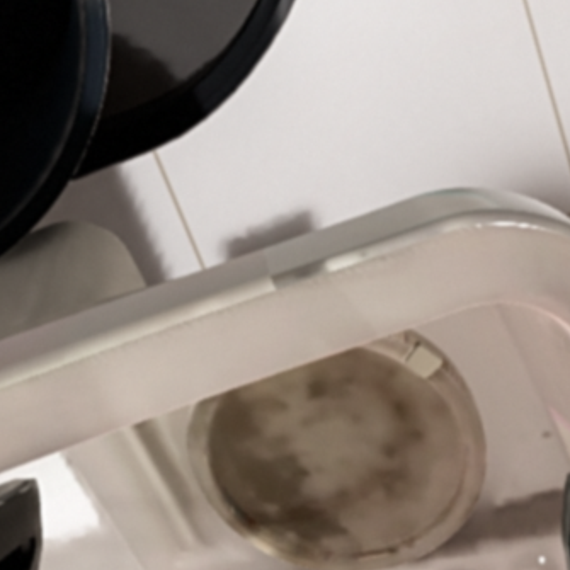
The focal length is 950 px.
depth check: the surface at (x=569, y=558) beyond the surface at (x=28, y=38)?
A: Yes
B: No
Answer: B
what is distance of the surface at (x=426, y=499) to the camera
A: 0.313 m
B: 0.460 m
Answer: A
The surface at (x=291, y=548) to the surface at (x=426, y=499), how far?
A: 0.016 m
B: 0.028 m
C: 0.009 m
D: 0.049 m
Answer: D
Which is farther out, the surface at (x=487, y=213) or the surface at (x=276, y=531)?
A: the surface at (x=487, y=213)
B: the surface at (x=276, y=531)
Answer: B
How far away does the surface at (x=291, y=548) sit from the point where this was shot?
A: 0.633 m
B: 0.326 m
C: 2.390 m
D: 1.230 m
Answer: B
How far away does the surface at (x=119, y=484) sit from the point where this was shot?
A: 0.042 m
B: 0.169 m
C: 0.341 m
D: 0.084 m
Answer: C
